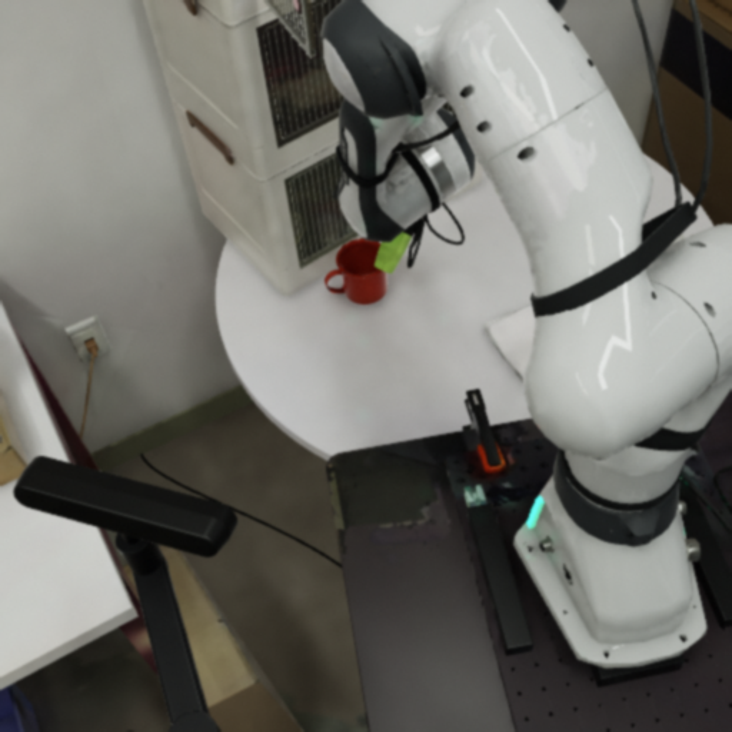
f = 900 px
Report the depth value at the clamp at (476, 408). Reply in plain English.
Answer: 3.6 feet from the camera.
Report the depth value at the red mug at (355, 282). Reply in plain English.
Answer: 5.0 feet from the camera.
Report the depth value at the spot at pixel (295, 276). Reply in plain English.
Answer: 5.2 feet from the camera.
Report the depth value at the spot at pixel (372, 459). Reply in plain English.
Answer: 3.7 feet from the camera.
Report the depth value at the spot at pixel (219, 290). Reply in plain English.
Answer: 5.3 feet from the camera.
